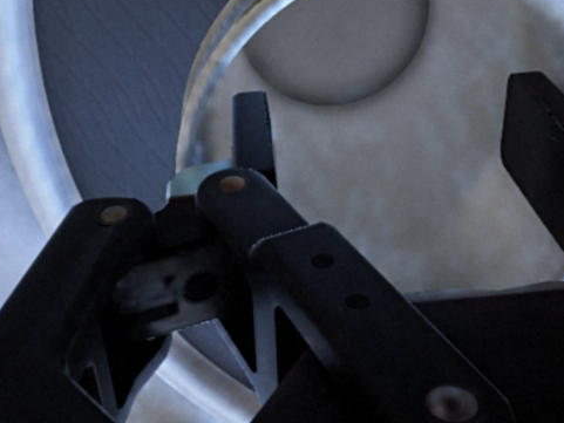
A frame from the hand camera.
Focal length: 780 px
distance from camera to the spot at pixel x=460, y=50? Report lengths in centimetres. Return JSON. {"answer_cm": 22.0}
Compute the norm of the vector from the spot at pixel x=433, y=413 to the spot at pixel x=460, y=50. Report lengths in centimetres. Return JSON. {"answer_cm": 16.2}
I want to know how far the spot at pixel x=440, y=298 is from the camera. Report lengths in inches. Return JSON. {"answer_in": 4.1}
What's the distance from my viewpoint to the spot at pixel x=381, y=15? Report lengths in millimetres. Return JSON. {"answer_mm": 241}
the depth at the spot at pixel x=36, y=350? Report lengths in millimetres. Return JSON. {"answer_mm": 92}
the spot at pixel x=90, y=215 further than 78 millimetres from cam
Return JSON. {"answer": true}
